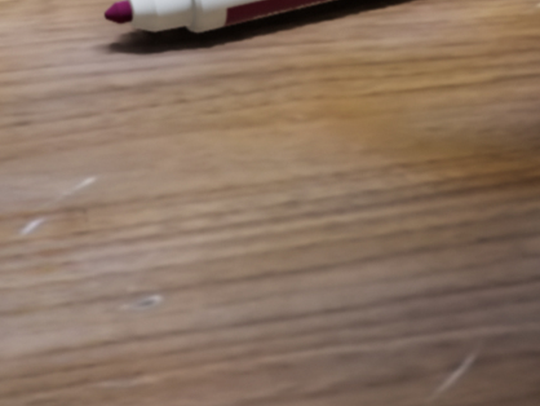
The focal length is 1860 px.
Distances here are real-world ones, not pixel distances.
How far is the spot at pixel (362, 111) away from the spot at pixel (399, 272)?

6 cm

The spot at pixel (380, 101) further away than the spot at pixel (58, 325)? (yes/no)

yes

Along the viewing direction, how far away is the spot at pixel (203, 12)?

44 cm

Compute the norm of the vector from the spot at pixel (58, 325) to the spot at pixel (203, 12).

11 cm

